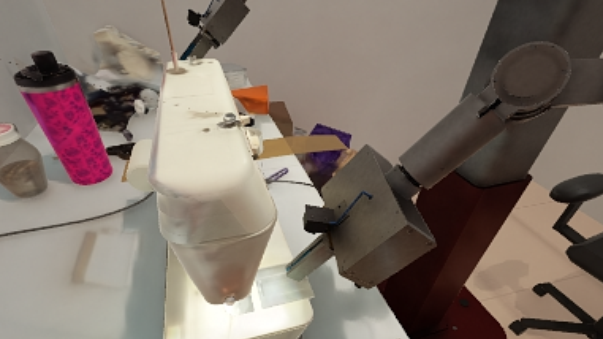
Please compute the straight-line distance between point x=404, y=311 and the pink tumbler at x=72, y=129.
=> Estimated: 92.0cm.
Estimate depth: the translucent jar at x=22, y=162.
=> 57.1cm or so.
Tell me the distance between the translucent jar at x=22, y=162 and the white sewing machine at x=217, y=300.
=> Roughly 57.5cm.
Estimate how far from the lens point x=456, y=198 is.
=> The depth is 61.0cm.
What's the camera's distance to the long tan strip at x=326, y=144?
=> It's roughly 88.3cm from the lens.
